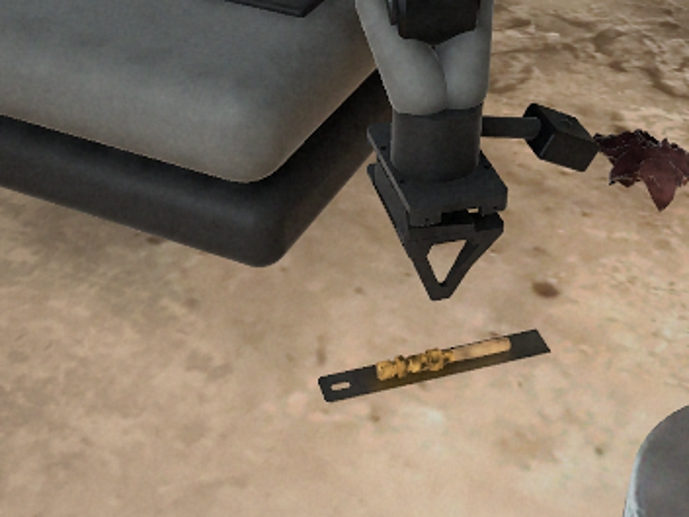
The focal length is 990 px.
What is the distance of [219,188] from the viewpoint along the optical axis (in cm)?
76.2

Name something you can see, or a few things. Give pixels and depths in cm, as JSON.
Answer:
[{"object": "dark red cloth rag", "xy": [654, 168], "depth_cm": 92.1}, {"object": "brass fitting", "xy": [428, 361], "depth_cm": 75.8}]

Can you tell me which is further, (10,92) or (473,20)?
(10,92)

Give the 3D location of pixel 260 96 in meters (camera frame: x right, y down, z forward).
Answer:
(-0.060, -0.117, 0.718)

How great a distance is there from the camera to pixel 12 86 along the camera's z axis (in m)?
0.787

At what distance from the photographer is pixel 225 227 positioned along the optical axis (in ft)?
2.492

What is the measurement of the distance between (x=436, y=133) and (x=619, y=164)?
15.49 inches

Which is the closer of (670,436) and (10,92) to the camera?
(670,436)

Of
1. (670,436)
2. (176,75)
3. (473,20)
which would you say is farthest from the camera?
(176,75)

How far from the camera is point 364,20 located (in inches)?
23.27

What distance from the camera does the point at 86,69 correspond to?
75.5 centimetres

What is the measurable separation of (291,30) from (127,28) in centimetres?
12.7

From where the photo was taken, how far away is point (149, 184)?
779 millimetres

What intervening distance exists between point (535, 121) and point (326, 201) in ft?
0.777

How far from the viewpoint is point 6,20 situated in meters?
0.793

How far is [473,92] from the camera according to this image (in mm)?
595

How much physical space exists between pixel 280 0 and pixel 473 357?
1.071 feet

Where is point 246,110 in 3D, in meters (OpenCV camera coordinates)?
(-0.070, -0.106, 0.713)
